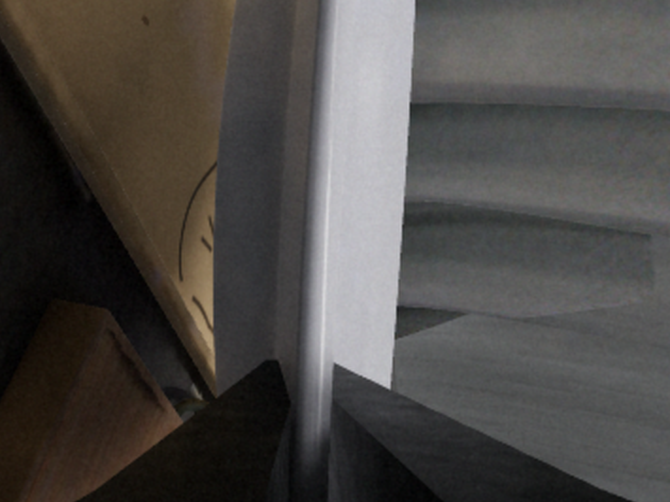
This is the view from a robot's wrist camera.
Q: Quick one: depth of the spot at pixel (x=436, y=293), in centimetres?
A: The camera sees the spot at pixel (x=436, y=293) at a depth of 69.3 centimetres.
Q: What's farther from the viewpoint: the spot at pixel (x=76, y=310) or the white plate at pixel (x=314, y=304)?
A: Of the spot at pixel (x=76, y=310) and the white plate at pixel (x=314, y=304), the one sitting further away is the spot at pixel (x=76, y=310).
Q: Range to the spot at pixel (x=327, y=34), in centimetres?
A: The spot at pixel (x=327, y=34) lies at roughly 6.1 centimetres from the camera.
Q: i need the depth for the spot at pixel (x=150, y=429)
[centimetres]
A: From the lens, the spot at pixel (x=150, y=429) is about 22.9 centimetres away.
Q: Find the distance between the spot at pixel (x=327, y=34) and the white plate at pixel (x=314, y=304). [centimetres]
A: A straight line from the spot at pixel (x=327, y=34) to the white plate at pixel (x=314, y=304) would be 2.1 centimetres long.
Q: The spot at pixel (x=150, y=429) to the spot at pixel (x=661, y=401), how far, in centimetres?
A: The straight-line distance between the spot at pixel (x=150, y=429) and the spot at pixel (x=661, y=401) is 62.0 centimetres.
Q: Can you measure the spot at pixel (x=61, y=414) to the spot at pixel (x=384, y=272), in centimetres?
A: From the spot at pixel (x=61, y=414) to the spot at pixel (x=384, y=272) it is 10.3 centimetres.
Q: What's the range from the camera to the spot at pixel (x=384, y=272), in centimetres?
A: From the viewpoint of this photo, the spot at pixel (x=384, y=272) is 24.3 centimetres away.
